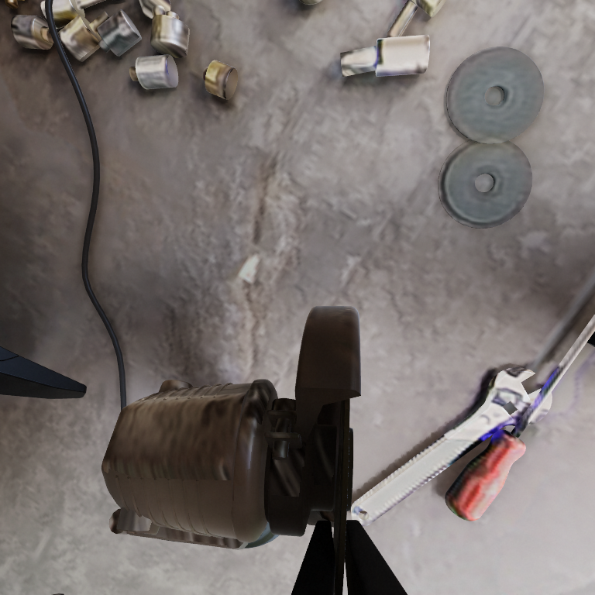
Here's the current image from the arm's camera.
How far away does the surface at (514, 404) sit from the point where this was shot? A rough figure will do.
36 centimetres.
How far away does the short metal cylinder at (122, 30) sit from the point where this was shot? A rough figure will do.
34 centimetres.
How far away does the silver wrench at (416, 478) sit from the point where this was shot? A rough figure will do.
38 centimetres.
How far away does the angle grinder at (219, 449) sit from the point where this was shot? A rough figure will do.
13 centimetres.
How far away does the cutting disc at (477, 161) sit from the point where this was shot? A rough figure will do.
34 centimetres.
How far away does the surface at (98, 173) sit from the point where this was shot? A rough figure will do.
37 centimetres.
